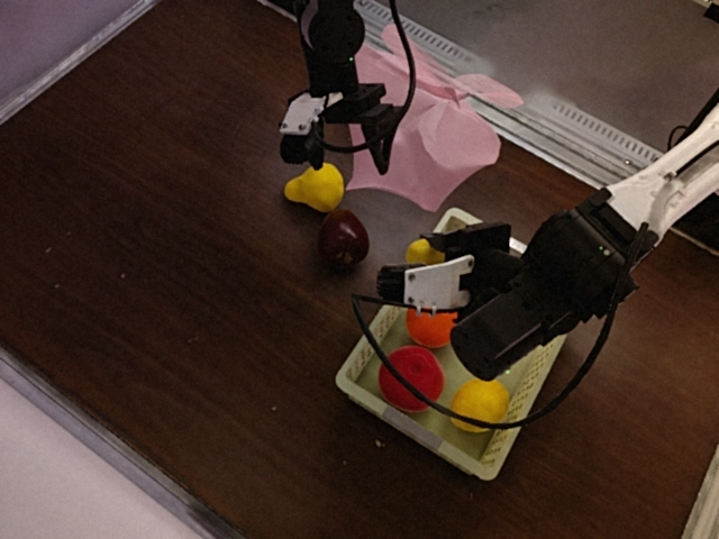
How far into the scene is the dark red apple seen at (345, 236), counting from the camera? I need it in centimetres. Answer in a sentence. The distance from the camera to the dark red apple seen at (345, 236) is 84.5 cm.
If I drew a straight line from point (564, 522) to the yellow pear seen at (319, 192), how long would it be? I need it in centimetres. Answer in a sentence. Taking depth into account, point (564, 522) and the yellow pear seen at (319, 192) are 52.5 cm apart.
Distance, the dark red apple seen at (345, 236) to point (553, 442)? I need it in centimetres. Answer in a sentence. Point (553, 442) lies at a distance from the dark red apple seen at (345, 236) of about 37.6 cm.
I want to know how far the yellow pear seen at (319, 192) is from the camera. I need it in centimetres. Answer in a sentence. The camera is separated from the yellow pear seen at (319, 192) by 89.0 cm.
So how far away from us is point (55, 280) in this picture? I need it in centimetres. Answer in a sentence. Seen from the camera, point (55, 280) lies at a depth of 86.2 cm.
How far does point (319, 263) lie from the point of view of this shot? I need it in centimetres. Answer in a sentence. The distance between the lens and point (319, 263) is 90.4 cm.
